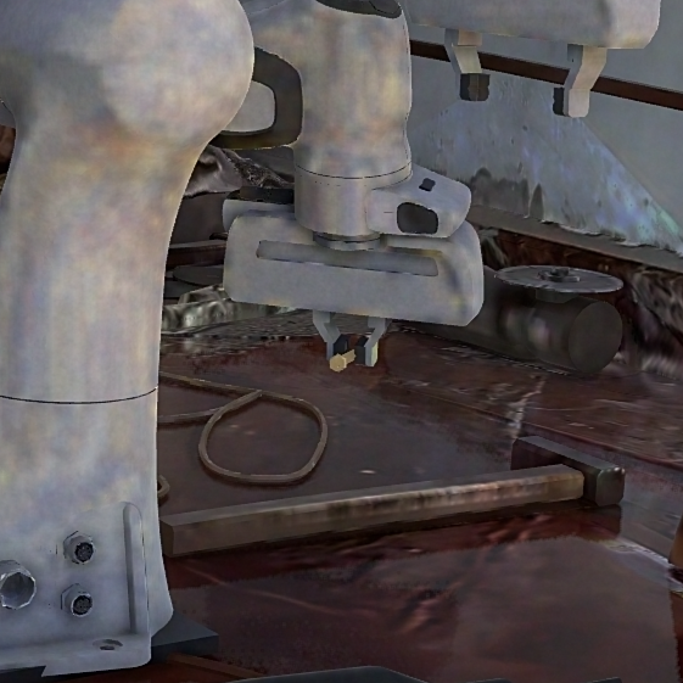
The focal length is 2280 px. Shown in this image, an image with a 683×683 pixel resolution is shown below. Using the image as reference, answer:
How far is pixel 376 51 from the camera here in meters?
1.642

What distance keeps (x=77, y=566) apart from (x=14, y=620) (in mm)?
45

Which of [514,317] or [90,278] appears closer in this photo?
[90,278]

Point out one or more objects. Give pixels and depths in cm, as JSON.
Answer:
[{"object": "hammer", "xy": [352, 510], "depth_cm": 154.0}, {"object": "angle grinder", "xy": [560, 315], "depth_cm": 208.0}]

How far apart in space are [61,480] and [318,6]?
1.724 feet

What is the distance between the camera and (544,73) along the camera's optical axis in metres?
1.733

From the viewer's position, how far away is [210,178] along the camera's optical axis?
252.1 centimetres

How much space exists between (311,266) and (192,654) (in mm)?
517

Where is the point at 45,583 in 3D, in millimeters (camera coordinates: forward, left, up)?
(1242, 161, -132)

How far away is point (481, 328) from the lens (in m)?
2.160

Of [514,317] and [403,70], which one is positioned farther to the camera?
[514,317]

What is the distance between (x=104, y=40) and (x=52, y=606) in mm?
316

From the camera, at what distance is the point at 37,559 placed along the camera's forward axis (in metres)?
1.236

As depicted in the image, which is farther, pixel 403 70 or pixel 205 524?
pixel 403 70

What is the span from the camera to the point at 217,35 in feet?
3.805

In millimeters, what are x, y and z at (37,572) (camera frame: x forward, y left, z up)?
(1238, 165, -126)

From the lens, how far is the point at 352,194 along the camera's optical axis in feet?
5.512

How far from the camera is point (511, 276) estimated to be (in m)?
2.100
